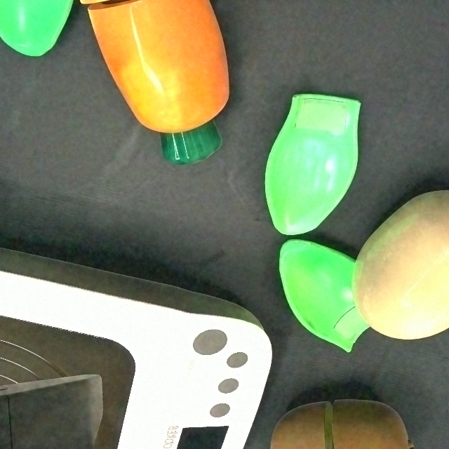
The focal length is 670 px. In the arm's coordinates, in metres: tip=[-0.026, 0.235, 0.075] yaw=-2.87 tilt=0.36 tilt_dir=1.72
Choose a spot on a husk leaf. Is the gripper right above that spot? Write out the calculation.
Husk leaf: at (298, 171)
Spot straight below the gripper: (274, 202)
Offset right in the picture ≈ 0.008 m
Offset up in the picture ≈ 0.008 m
Picture right, in the arm's axes = (cos(yaw), sin(yaw)) = (cos(-2.87), sin(-2.87)) = (-0.963, -0.268)
Picture up, in the arm's axes = (-sin(yaw), cos(yaw)) = (0.268, -0.963)
Move = offset right × picture right + offset up × picture up = 0.008 × (-0.963, -0.268) + 0.008 × (0.268, -0.963) = (-0.006, -0.010) m
Target = tip + move = (-0.026, 0.235) + (-0.006, -0.010) = (-0.032, 0.225) m
Length of the move = √((-0.006)² + (-0.010)²) = 0.012 m
Lined up (within 0.02 m)? 0.012 < 0.02, so yes
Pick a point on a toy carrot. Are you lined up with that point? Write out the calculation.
Toy carrot: at (169, 49)
Spot straight below the gripper: (274, 202)
Offset right in the picture ≈ -0.032 m
Offset up in the picture ≈ 0.063 m
Picture right, in the arm's axes = (cos(yaw), sin(yaw)) = (cos(-2.87), sin(-2.87)) = (-0.963, -0.268)
Picture up, in the arm's axes = (-sin(yaw), cos(yaw)) = (0.268, -0.963)
Move = offset right × picture right + offset up × picture up = -0.032 × (-0.963, -0.268) + 0.063 × (0.268, -0.963) = (0.048, -0.052) m
Target = tip + move = (-0.026, 0.235) + (0.048, -0.052) = (0.022, 0.183) m
Length of the move = √(0.048² + (-0.052)²) = 0.071 m
Lined up (within 0.02 m)? 0.071 ≥ 0.02, so no
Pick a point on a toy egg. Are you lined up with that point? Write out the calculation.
Toy egg: at (418, 262)
Spot straight below the gripper: (274, 202)
Offset right in the picture ≈ 0.048 m
Offset up in the picture ≈ -0.007 m
Picture right, in the arm's axes = (cos(yaw), sin(yaw)) = (cos(-2.87), sin(-2.87)) = (-0.963, -0.268)
Picture up, in the arm's axes = (-sin(yaw), cos(yaw)) = (0.268, -0.963)
Move = offset right × picture right + offset up × picture up = 0.048 × (-0.963, -0.268) + (-0.007) × (0.268, -0.963) = (-0.048, -0.006) m
Target = tip + move = (-0.026, 0.235) + (-0.048, -0.006) = (-0.074, 0.229) m
Length of the move = √((-0.048)² + (-0.006)²) = 0.048 m
Lined up (within 0.02 m)? 0.048 ≥ 0.02, so no
